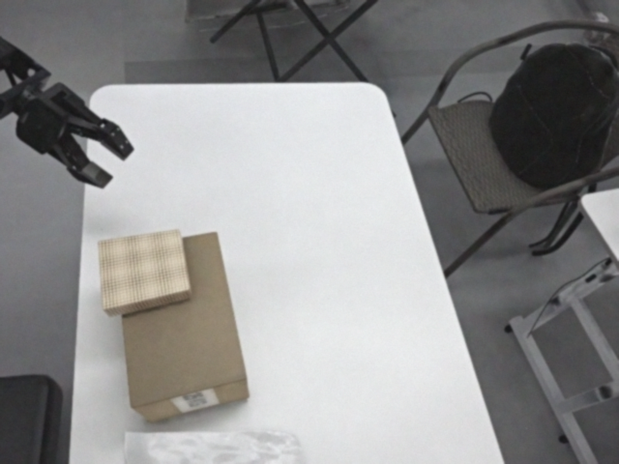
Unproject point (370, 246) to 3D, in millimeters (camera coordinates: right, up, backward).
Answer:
(108, -26, -891)

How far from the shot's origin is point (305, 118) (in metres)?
1.020

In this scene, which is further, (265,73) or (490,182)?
(265,73)

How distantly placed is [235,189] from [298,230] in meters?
0.136

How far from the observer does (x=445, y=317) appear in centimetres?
84.4

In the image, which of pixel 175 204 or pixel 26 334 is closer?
pixel 175 204

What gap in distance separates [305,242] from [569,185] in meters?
0.787

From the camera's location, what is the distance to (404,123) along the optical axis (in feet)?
7.050

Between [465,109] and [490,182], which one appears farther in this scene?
[465,109]

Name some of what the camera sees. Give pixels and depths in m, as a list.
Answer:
- backpack [580, 106]: 1.303 m
- brown cardboard box [200, 348]: 0.643 m
- beige plaid box [133, 272]: 0.656 m

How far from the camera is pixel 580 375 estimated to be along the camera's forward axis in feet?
5.514

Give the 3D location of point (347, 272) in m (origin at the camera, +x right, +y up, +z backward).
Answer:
(0.065, -0.068, -0.859)

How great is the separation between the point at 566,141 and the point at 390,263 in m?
0.778

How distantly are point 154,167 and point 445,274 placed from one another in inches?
41.27

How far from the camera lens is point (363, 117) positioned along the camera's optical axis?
1045 millimetres

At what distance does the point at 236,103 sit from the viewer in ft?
3.321

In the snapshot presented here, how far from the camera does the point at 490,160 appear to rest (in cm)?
153.6

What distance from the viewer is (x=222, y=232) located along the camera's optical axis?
86.2 cm
